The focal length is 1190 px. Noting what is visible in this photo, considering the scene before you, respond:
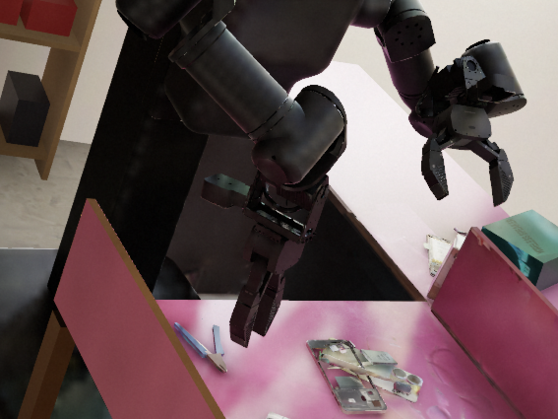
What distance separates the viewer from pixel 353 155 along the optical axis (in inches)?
101.46

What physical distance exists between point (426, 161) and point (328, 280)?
49.71 inches

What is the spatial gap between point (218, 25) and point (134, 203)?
83.3 cm

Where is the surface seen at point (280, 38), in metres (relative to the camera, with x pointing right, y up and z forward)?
(0.003, 0.277, 1.932)

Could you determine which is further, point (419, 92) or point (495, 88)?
point (419, 92)

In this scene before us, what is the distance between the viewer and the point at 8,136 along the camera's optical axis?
11.367 feet

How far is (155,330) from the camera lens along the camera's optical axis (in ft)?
4.832

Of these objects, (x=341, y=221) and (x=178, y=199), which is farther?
(x=341, y=221)

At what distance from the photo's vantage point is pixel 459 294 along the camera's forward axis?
80.86 inches

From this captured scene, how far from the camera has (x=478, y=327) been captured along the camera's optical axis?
79.13 inches

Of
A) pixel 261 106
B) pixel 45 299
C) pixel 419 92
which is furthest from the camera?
pixel 45 299

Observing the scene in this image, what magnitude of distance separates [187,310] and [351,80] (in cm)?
127.5

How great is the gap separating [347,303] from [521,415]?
0.343 meters

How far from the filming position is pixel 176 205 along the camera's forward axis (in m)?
2.324

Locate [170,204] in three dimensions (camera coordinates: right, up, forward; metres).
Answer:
(-0.211, 0.010, 2.315)

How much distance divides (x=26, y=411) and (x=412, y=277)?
760 millimetres

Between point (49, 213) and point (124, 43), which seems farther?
point (49, 213)

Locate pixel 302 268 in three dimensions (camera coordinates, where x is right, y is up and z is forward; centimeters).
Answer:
(6.4, -16.1, 322.8)

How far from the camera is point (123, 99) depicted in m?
2.248

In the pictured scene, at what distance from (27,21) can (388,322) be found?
5.623 feet

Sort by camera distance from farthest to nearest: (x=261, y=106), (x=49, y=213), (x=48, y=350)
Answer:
(x=49, y=213), (x=48, y=350), (x=261, y=106)

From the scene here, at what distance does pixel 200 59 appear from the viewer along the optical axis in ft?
4.876

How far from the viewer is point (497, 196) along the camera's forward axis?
1945 millimetres
